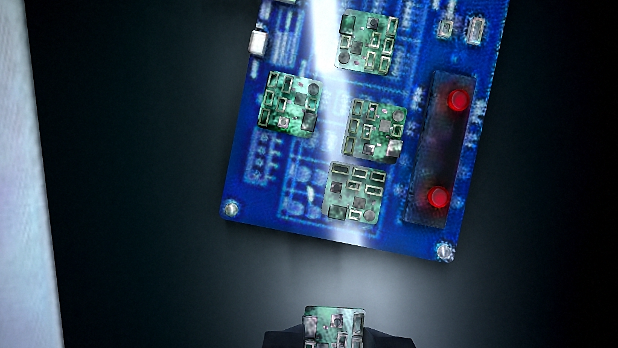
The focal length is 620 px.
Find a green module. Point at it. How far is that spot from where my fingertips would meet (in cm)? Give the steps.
Where the fingertips would meet: pixel (333, 333), depth ≈ 22.9 cm
Green module: pixel (345, 194), depth ≈ 25.8 cm
Ahead = object depth - fingertip depth = 25.8 - 22.9 = 2.9 cm
Right of the fingertips ≈ 0.6 cm
Down from the fingertips ≈ -5.1 cm
Total distance = √(ahead² + right² + down²) = √(2.9² + 0.6² + (-5.1)²) = 5.9 cm
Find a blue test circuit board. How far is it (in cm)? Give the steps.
Position in the image: (452, 65)
Opposite edges: (244, 85), (481, 132)
Apparent size = √((481 - 244)² + (132 - 85)²) = 242 px
True size ≈ 10.1 cm
Distance = focal length · true size / apparent size = 620 · 10.1 / 242 = 25.9 cm
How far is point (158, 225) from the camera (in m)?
0.28
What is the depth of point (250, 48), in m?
0.25
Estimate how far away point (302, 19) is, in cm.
25.7
